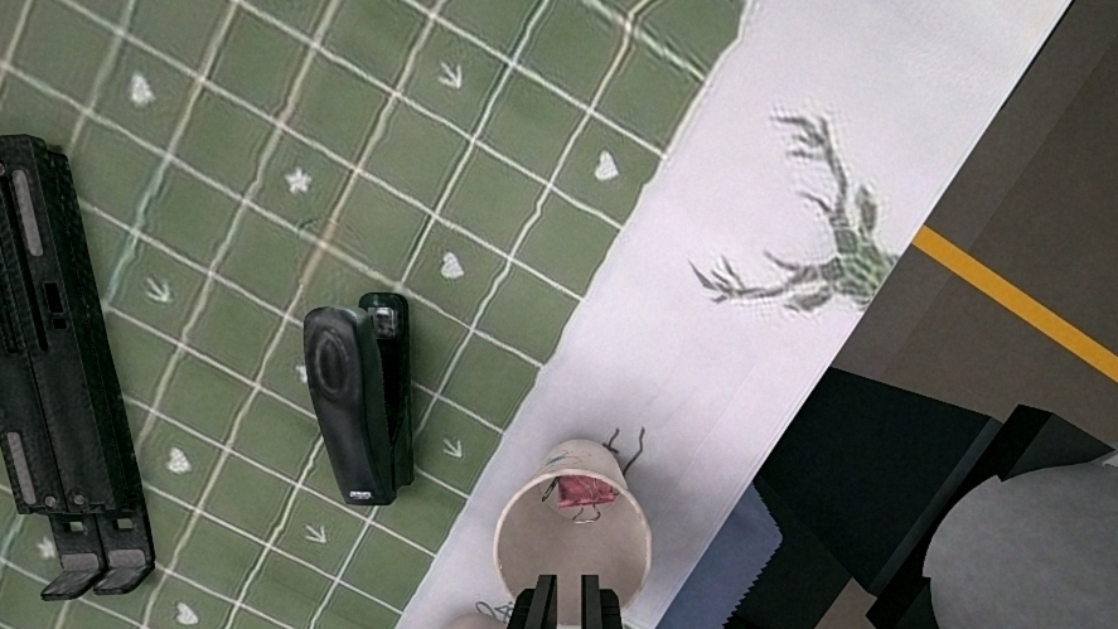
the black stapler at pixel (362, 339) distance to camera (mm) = 203
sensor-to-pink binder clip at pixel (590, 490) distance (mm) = 247
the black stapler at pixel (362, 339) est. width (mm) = 57
